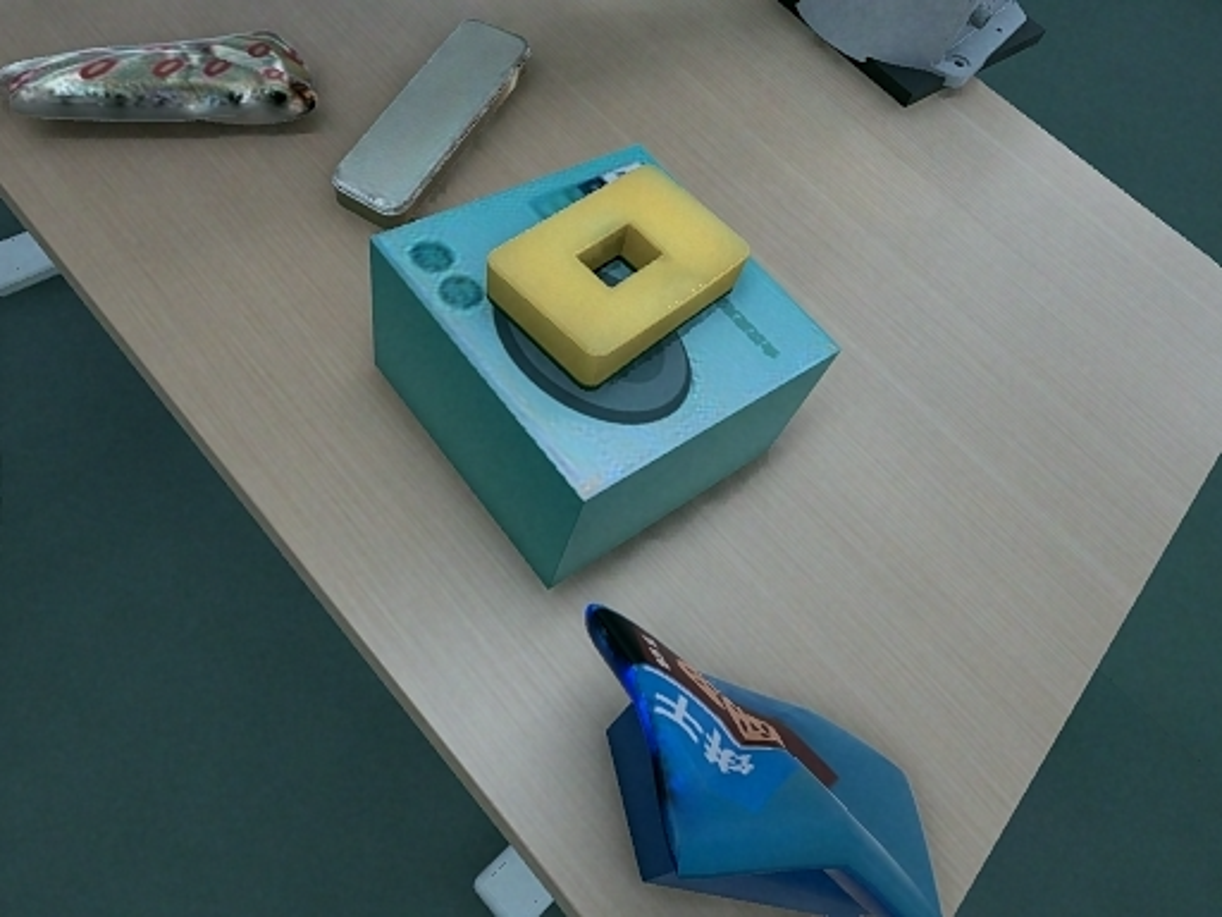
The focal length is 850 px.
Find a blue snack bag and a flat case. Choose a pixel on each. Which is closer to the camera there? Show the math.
Blue snack bag: pixel (846, 827), depth ≈ 27.5 cm
Flat case: pixel (397, 189), depth ≈ 47.4 cm
Compare the depths: 27.5 < 47.4
Closer to the camera: blue snack bag
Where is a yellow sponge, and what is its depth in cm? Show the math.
Pixel: (593, 235)
Edges: (569, 205), (665, 338)
Apparent size = √((665 − 569)² + (338 − 205)²) = 164 px
True size ≈ 7.0 cm
Distance = focal length × true size / apparent size = 850 × 7.0 / 164 = 36.3 cm
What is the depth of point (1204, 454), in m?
0.53
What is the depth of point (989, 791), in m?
0.39
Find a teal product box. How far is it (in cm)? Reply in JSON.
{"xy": [533, 445], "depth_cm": 33.0}
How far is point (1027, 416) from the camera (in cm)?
51.8
